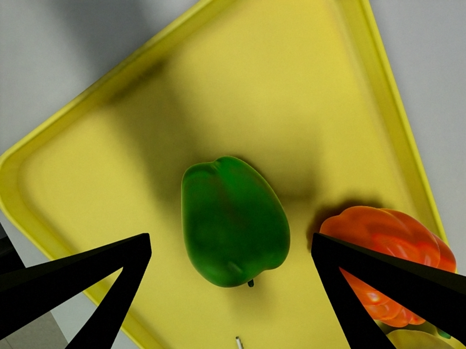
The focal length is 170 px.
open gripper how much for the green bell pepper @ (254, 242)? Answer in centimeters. 6.5 centimeters
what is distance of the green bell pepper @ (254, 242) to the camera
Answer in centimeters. 9.8 centimeters
